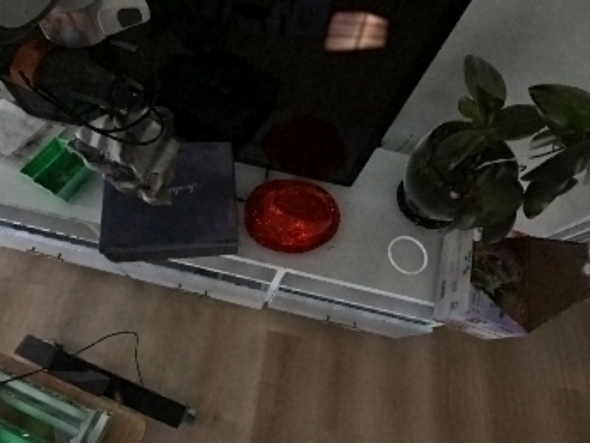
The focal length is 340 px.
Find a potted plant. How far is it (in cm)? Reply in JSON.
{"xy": [452, 180], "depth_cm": 79.2}
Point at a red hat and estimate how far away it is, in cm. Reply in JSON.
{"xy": [267, 218], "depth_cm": 86.7}
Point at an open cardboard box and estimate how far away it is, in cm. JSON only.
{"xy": [546, 271], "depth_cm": 74.8}
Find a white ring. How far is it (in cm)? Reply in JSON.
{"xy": [402, 257], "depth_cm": 92.6}
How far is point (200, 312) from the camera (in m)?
1.40
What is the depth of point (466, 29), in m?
0.77
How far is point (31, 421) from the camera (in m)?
0.61
